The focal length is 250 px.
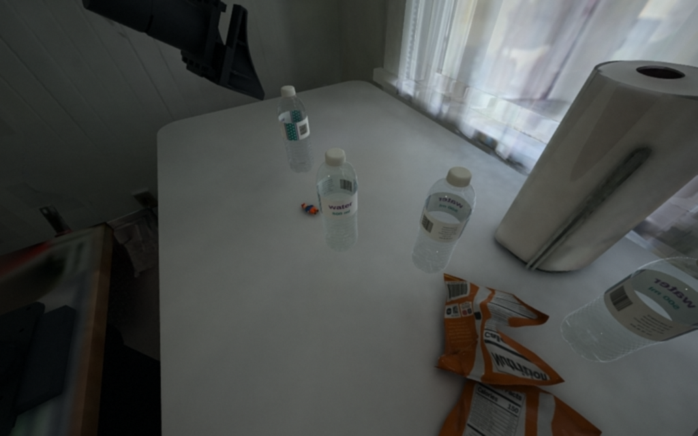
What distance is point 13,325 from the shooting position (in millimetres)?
395

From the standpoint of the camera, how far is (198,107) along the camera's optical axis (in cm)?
116.9

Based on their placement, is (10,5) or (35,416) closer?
(35,416)

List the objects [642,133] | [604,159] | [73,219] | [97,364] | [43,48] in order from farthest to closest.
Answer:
[73,219] > [43,48] > [97,364] > [604,159] > [642,133]

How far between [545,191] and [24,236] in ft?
6.425

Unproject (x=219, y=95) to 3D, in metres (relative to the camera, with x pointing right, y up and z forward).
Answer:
(-0.605, 0.576, 1.180)

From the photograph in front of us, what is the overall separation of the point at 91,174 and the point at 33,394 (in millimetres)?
1174

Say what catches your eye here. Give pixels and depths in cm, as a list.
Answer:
- orange snack bag [470, 339]: 32.8 cm
- water bottle [338, 224]: 40.5 cm

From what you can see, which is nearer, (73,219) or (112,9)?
(112,9)

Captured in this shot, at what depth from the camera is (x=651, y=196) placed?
305 millimetres

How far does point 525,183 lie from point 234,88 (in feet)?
1.522

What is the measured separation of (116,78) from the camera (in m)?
0.979

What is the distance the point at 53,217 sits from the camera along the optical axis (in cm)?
65.1

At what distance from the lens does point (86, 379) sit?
36.8 centimetres

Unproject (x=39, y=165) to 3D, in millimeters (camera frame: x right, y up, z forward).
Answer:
(-1269, 216, 1032)

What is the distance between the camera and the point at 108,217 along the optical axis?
4.220 ft

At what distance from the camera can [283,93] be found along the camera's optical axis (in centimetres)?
50.9

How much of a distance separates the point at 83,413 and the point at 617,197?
0.748 meters
